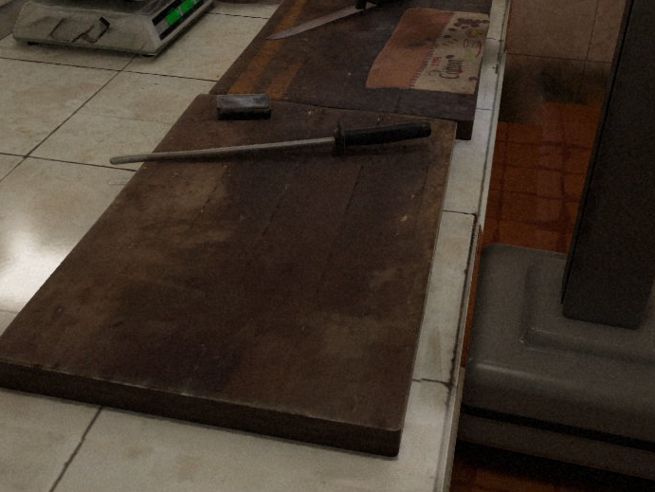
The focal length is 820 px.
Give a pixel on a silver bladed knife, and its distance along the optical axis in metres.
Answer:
(285, 35), 1.466 metres

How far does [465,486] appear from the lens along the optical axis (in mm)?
1812

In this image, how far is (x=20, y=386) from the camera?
782 mm

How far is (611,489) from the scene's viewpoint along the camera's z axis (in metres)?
1.811

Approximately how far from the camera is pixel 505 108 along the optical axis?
327.2 centimetres

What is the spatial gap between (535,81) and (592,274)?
5.565ft

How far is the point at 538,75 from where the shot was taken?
3168mm

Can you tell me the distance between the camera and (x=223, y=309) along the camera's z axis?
0.838 metres

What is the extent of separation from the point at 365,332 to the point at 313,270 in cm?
11.7

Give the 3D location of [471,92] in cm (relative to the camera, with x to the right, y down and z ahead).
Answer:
(22.3, -23.8, 127.6)

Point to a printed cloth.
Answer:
(414, 62)

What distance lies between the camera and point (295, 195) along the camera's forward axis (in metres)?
1.029

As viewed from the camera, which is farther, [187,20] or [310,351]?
[187,20]

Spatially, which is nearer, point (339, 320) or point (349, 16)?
point (339, 320)

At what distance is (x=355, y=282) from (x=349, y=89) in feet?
1.620

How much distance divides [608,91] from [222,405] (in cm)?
108.9

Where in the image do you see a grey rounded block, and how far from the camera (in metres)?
(229,105), 1.188 metres

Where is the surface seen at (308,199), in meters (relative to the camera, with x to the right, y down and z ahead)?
(-0.024, -0.058, 1.022)

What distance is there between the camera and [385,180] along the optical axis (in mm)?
1060

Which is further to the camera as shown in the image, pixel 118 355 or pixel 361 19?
pixel 361 19
